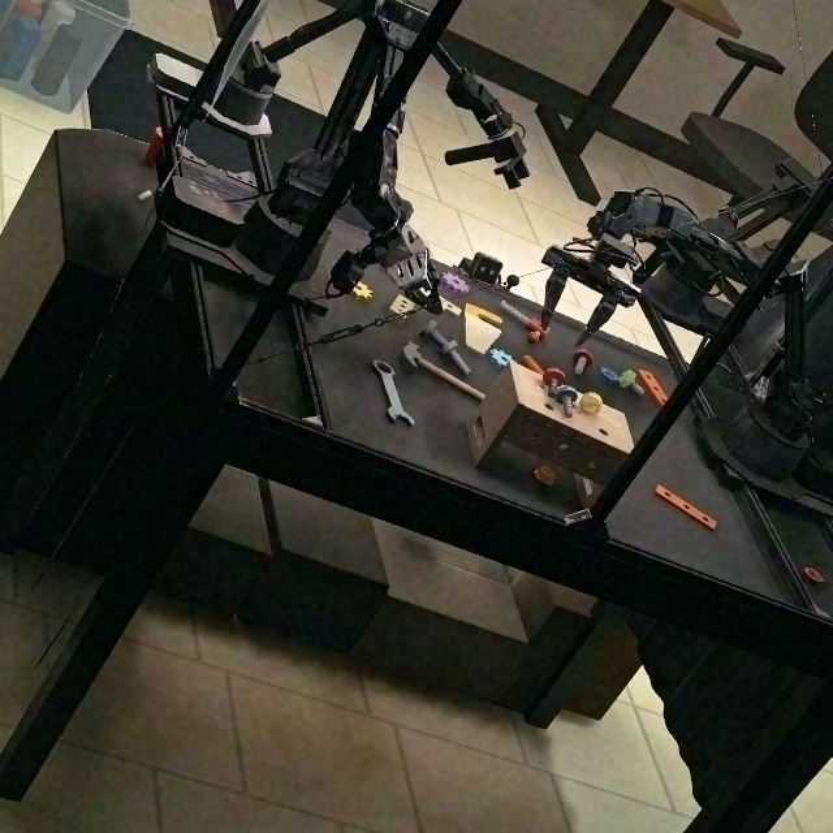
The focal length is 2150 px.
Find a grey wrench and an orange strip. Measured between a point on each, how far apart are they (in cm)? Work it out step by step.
Grey wrench: at (392, 401), depth ≈ 315.6 cm
Orange strip: at (712, 523), depth ≈ 340.9 cm
Gap in the image plane ≈ 54.1 cm
Depth gap = 340.9 - 315.6 = 25.3 cm
Straight-line distance = √(gap in the image plane² + depth gap²) = √(54.1² + 25.3²) = 59.7 cm
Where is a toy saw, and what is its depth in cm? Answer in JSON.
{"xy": [474, 332], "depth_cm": 352.7}
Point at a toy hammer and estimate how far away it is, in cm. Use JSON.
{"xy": [411, 358], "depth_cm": 328.4}
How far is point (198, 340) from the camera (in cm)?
300.2
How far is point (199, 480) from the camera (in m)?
2.957
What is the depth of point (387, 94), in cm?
267.7
